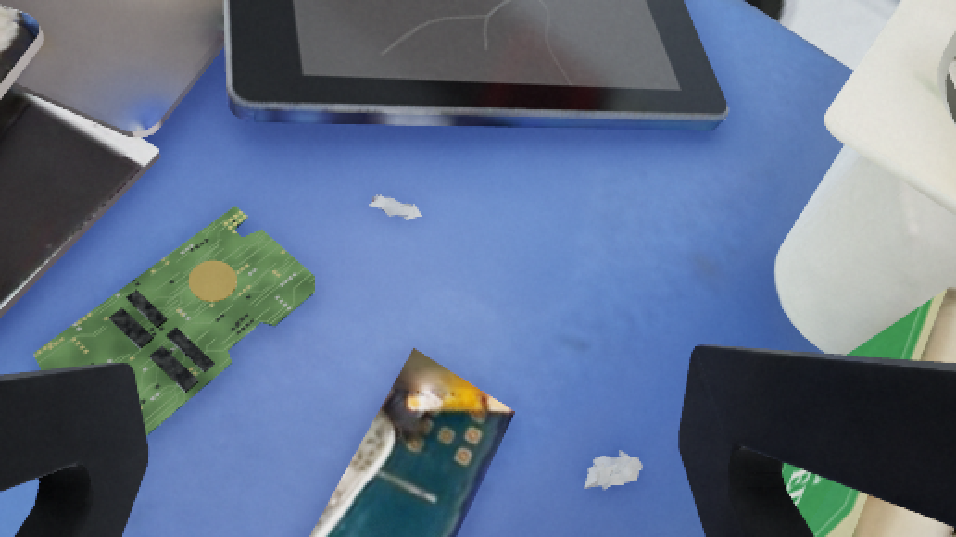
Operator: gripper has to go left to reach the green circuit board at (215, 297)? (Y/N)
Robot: Y
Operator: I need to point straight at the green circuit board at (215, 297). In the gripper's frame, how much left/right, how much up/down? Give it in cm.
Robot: It's 6.7 centimetres left and 3.3 centimetres down in the gripper's frame.
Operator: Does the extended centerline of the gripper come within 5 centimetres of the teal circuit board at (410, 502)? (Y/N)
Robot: N
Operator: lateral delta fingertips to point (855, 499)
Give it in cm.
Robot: It's 10.1 centimetres right.
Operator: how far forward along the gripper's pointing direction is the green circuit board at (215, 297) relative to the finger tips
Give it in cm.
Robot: It's 13.3 centimetres.
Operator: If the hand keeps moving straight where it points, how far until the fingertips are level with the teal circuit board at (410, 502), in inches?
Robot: 3.7 inches in the pointing direction.
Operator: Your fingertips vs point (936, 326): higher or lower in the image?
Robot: The fingertips are lower in the image.
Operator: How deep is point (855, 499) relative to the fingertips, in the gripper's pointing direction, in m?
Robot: Around 0.058 metres forward.
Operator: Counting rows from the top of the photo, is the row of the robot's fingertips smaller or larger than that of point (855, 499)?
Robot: The row number is smaller for the robot's fingertips.
